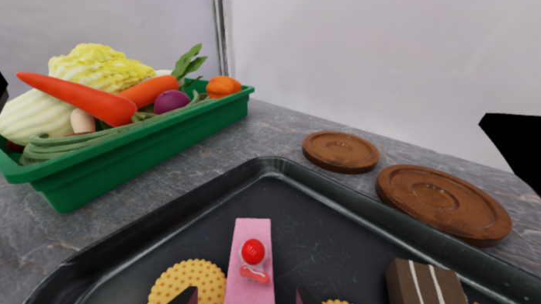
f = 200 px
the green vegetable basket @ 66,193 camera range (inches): 7.2
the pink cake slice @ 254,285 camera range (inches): 4.5
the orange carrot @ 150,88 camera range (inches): 12.3
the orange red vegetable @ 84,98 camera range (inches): 9.1
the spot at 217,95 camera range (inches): 15.1
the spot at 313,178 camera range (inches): 8.9
